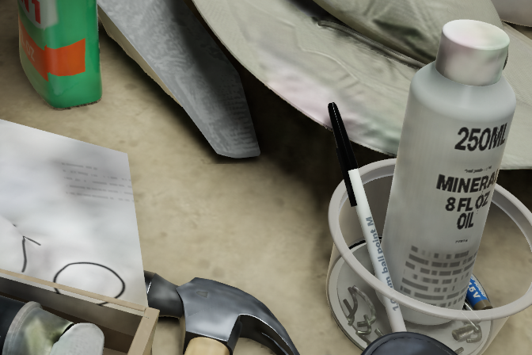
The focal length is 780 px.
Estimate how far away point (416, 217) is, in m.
0.407
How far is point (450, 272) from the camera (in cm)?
41.7
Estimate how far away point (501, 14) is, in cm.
73.3
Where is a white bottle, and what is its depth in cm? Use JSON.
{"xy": [424, 249], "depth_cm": 41.2}
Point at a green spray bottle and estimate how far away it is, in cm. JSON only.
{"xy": [43, 37], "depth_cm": 56.1}
